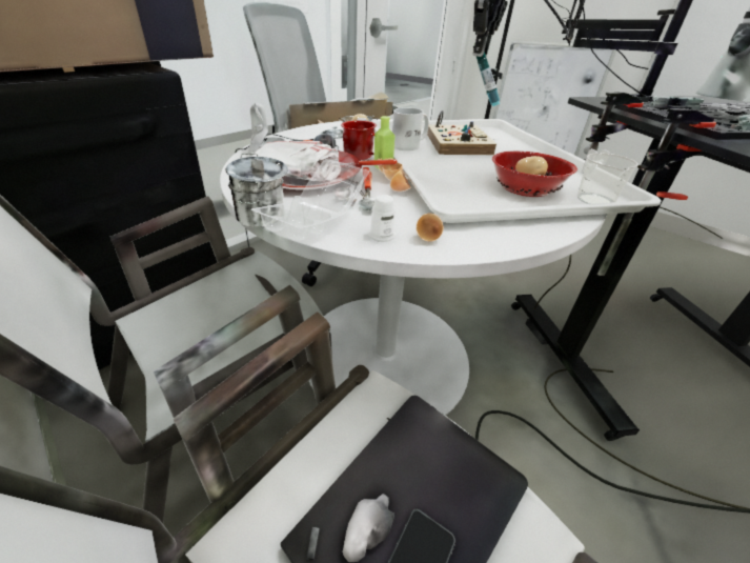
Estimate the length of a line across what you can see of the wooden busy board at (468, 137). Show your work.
Physical span ≈ 17.0 cm
Edges: (429, 137), (491, 137)
Span in pixels = 491 − 429 = 62 px
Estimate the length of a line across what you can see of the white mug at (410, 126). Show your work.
Physical span ≈ 12.5 cm
Edges: (410, 107), (410, 150)
Span in pixels = 150 − 107 = 43 px
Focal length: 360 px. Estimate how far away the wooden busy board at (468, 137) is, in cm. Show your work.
Distance = focal length × physical span / span in pixels = 360 × 17.0 / 62 = 98.7 cm
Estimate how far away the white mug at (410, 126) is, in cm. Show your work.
Distance = focal length × physical span / span in pixels = 360 × 12.5 / 43 = 104.7 cm
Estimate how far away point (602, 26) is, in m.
1.04
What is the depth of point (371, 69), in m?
2.05
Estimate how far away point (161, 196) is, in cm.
114.4
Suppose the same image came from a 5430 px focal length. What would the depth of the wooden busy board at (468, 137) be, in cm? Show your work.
Distance = focal length × physical span / span in pixels = 5430 × 17.0 / 62 = 1488.9 cm
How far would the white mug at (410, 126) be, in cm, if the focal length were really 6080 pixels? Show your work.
Distance = focal length × physical span / span in pixels = 6080 × 12.5 / 43 = 1767.4 cm
